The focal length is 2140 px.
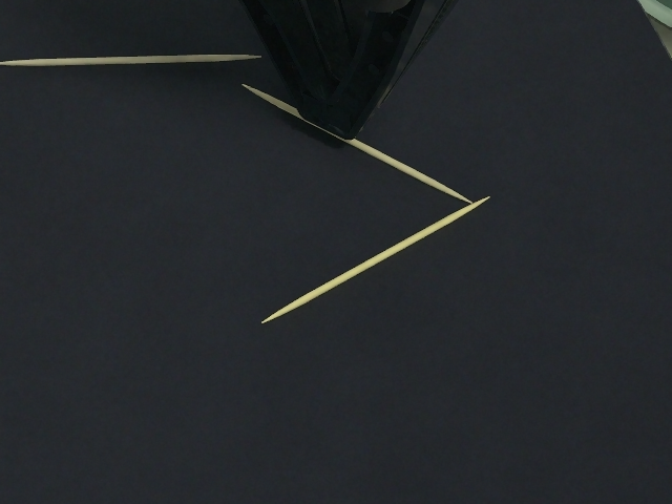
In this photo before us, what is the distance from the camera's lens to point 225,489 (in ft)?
1.369

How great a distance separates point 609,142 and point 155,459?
5.22 inches

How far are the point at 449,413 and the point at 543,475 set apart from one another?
0.023m

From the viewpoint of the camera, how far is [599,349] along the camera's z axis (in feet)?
1.457

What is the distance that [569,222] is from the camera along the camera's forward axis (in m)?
0.467

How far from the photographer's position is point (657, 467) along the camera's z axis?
1.396 feet

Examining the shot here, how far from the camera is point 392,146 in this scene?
47.9 centimetres

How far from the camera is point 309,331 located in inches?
17.47

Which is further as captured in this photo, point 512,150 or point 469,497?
point 512,150

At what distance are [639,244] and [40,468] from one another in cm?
13.9

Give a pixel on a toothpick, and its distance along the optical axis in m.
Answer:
(370, 151), 0.475 m

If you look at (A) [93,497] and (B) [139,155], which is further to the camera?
(B) [139,155]

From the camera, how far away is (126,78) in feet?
1.604

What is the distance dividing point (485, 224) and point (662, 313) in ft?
0.142

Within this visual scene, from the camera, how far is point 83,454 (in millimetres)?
421

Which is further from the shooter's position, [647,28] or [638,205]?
[647,28]

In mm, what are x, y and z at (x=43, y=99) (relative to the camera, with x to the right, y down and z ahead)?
(-66, -35, 483)

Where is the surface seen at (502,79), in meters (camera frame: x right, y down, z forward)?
(0.039, -0.040, 0.494)
